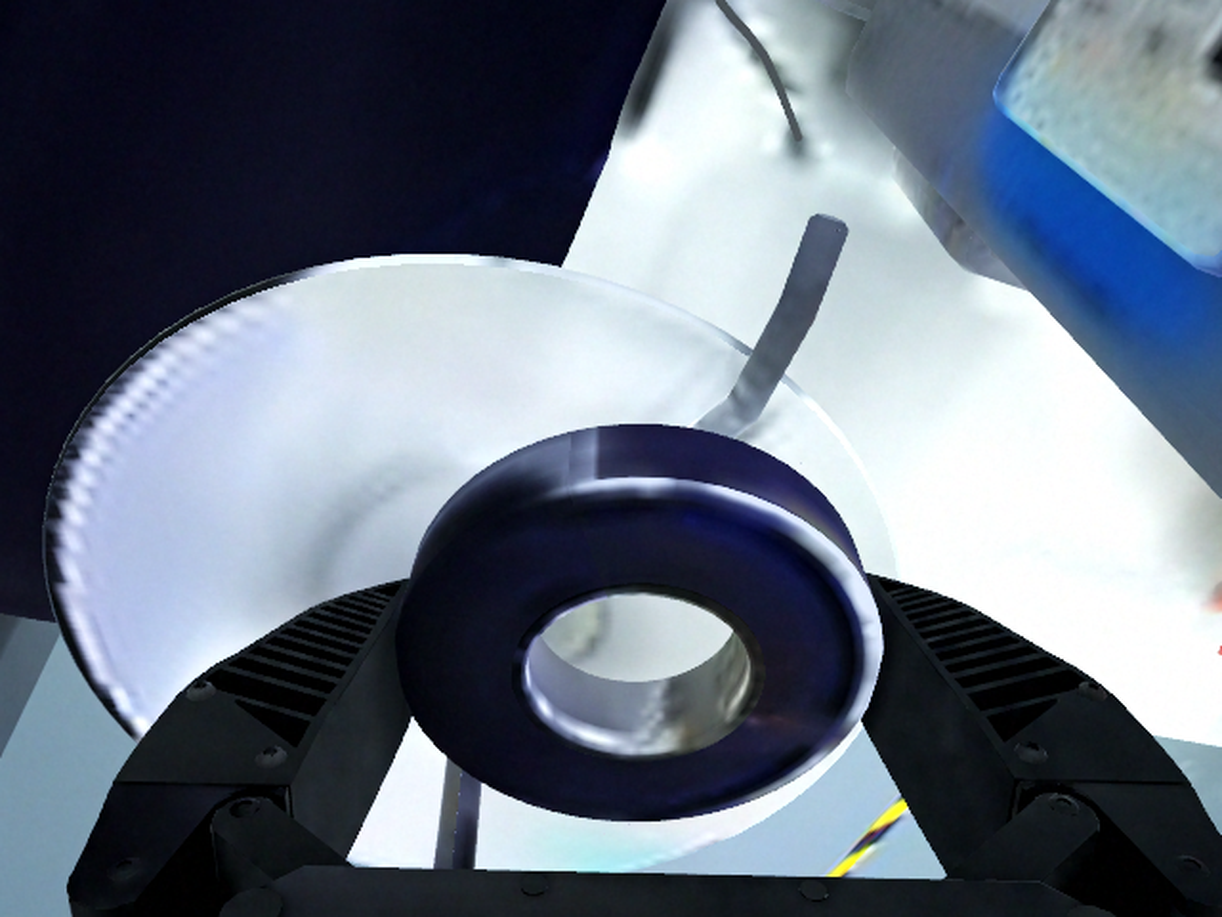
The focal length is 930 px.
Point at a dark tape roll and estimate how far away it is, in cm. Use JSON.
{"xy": [615, 509], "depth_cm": 14.4}
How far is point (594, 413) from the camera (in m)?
0.180
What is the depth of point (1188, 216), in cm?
11.2
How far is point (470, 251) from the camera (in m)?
0.254
